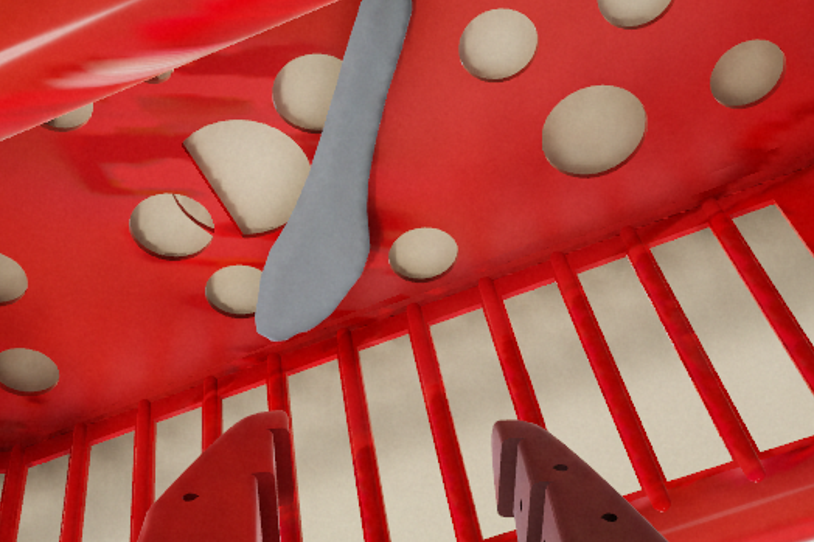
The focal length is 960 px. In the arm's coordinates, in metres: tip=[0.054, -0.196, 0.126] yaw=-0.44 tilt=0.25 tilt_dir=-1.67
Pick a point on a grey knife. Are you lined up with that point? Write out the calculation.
Grey knife: at (314, 289)
Going straight down, the gripper lands at: (359, 175)
Error right in the image ≈ -0.009 m
Error up in the image ≈ -0.026 m
Image right, in the arm's axes = (cos(yaw), sin(yaw)) = (cos(-0.44), sin(-0.44)) = (0.905, -0.426)
Image up, in the arm's axes = (-sin(yaw), cos(yaw)) = (0.426, 0.905)
Move = error right * image right + error up * image up = -0.009 * (0.905, -0.426) + (-0.026) * (0.426, 0.905) = (-0.019, -0.020) m
New position = tip + move = (0.054, -0.196) + (-0.019, -0.020) = (0.035, -0.216) m
Length of the move = sqrt((-0.019)^2 + (-0.020)^2) = 0.028 m
Lined up (within 0.02 m)? 0.028 >= 0.02, so no
